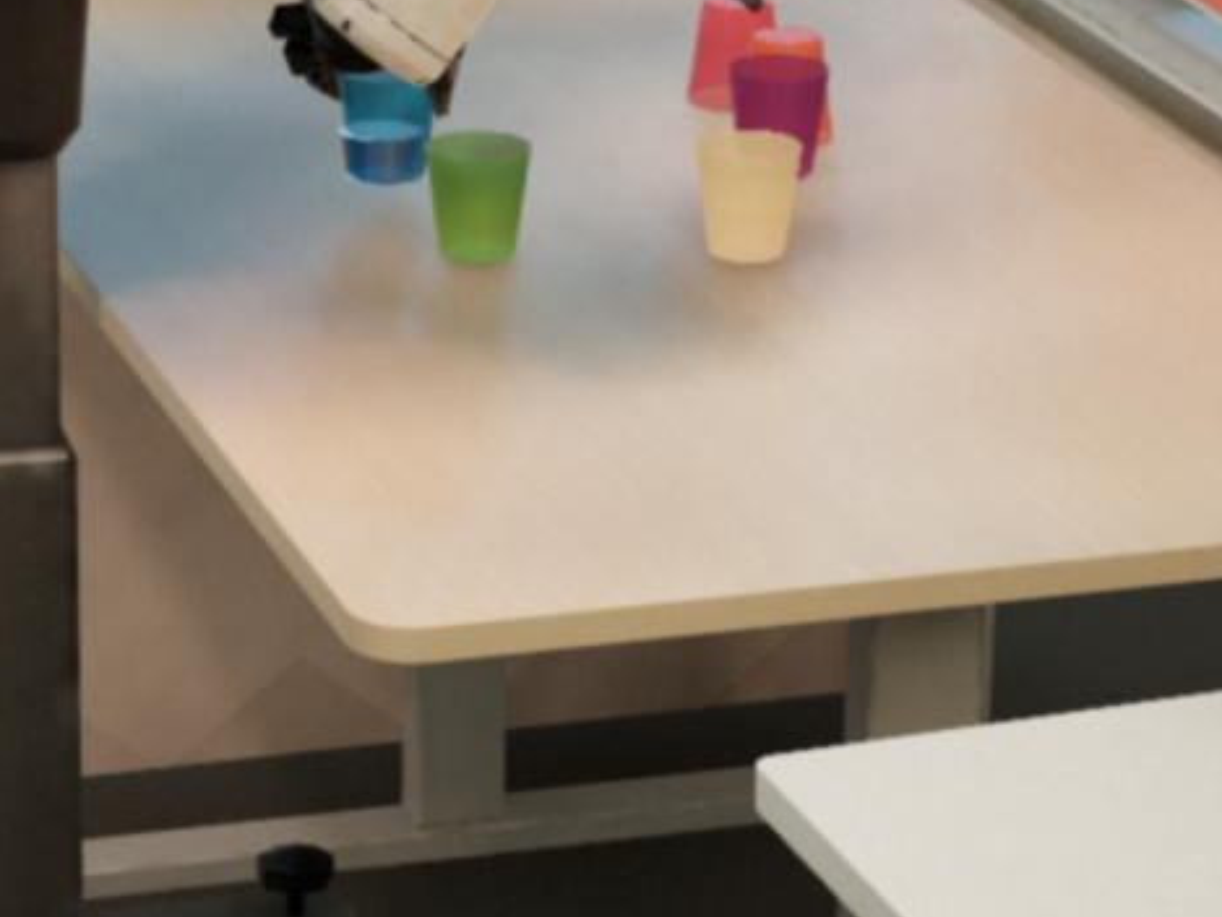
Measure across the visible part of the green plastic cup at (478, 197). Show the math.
Physical span ≈ 6.6 cm
Endpoints: (432, 197), (523, 197)
Span in pixels = 523 − 432 = 91 px
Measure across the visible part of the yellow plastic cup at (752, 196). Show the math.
Physical span ≈ 6.7 cm
Endpoints: (701, 196), (794, 196)
Span in pixels = 794 − 701 = 93 px
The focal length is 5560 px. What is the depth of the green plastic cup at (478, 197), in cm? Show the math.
Depth = focal length × physical span ÷ span in pixels = 5560 × 6.6 ÷ 91 = 403.3 cm
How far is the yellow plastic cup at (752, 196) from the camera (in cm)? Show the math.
Depth = focal length × physical span ÷ span in pixels = 5560 × 6.7 ÷ 93 = 400.6 cm
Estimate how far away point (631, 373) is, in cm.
380.8
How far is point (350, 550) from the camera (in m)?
3.481
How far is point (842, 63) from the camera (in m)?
4.551
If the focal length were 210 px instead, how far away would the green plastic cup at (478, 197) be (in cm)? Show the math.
Depth = focal length × physical span ÷ span in pixels = 210 × 6.6 ÷ 91 = 15.2 cm
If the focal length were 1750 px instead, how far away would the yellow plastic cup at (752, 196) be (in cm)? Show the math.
Depth = focal length × physical span ÷ span in pixels = 1750 × 6.7 ÷ 93 = 126.1 cm
